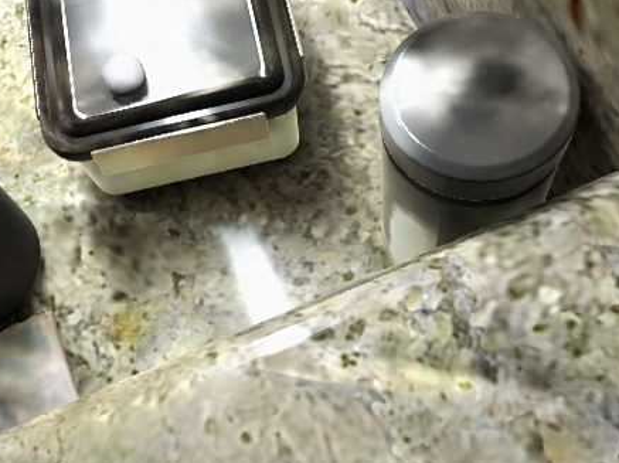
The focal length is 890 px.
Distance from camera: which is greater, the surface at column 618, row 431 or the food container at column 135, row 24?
the food container at column 135, row 24
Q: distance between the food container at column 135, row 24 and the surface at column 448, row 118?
approx. 6.6 inches
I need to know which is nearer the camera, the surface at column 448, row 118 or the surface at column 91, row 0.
the surface at column 448, row 118
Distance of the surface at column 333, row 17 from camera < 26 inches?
yes
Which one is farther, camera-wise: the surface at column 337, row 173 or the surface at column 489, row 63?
the surface at column 337, row 173
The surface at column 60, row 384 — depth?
approx. 15.6 inches
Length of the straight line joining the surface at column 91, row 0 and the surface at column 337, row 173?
approx. 5.6 inches
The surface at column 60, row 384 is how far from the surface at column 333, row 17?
approx. 9.2 inches
